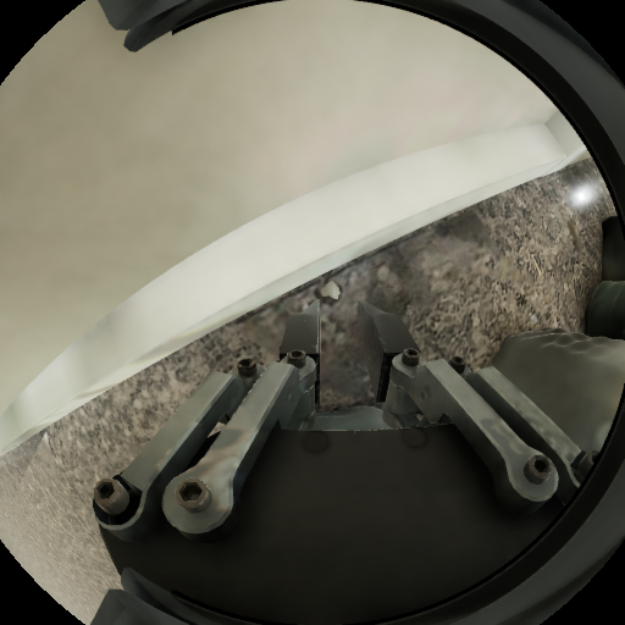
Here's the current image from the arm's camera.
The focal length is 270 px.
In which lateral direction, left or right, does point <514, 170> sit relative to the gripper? right
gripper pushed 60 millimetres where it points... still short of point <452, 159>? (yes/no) no
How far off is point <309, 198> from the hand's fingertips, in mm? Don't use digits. fifty-six millimetres
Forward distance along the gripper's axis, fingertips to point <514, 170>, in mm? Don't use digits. twenty-seven millimetres
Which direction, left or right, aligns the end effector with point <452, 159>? right
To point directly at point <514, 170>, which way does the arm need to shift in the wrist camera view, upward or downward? up
